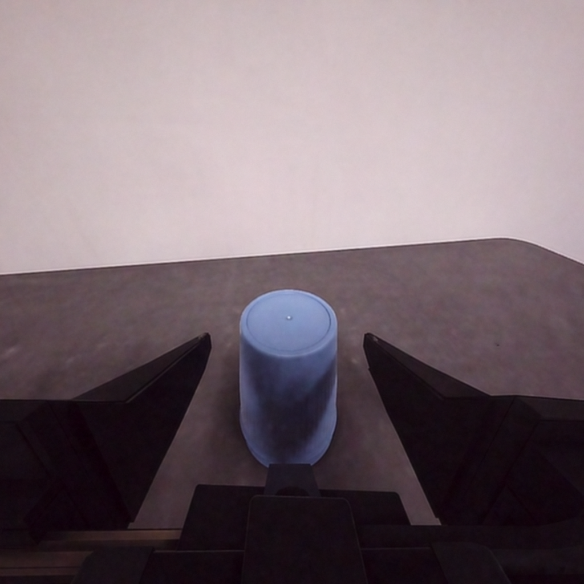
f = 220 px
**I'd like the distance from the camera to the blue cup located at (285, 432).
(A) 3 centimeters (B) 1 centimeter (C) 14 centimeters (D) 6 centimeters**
C

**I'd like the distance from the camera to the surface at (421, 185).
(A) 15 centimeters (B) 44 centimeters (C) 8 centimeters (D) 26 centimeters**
B

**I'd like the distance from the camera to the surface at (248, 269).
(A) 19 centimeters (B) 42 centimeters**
B

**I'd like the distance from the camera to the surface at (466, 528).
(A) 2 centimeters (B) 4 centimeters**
B

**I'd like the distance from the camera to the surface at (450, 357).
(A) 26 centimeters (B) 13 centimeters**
A

